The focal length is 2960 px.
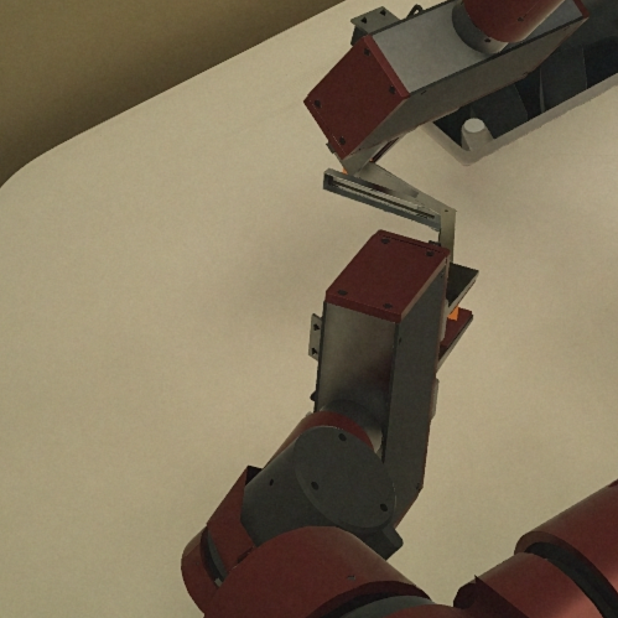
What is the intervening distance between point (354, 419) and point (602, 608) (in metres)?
0.490

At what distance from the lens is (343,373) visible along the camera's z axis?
61.21 inches

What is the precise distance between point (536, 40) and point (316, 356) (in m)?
0.228

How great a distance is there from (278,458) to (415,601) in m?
0.329

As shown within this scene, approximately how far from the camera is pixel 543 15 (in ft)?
5.382

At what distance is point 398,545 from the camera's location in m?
1.396

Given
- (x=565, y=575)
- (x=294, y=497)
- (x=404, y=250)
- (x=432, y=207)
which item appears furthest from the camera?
(x=432, y=207)

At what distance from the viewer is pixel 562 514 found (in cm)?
110.1

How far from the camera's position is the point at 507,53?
168.8cm

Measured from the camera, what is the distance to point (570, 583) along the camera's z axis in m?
1.067

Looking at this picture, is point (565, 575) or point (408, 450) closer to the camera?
point (565, 575)

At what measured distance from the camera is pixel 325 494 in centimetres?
138.6

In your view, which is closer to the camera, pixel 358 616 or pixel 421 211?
pixel 358 616

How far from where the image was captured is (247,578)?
1.106 metres

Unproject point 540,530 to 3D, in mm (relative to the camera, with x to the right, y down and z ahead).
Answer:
(86, 82, 1094)

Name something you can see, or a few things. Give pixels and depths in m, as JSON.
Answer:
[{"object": "silver stapler", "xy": [398, 198], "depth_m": 1.765}]

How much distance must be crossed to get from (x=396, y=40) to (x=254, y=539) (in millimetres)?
363

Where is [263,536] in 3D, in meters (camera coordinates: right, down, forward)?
(-0.022, 0.108, 1.404)
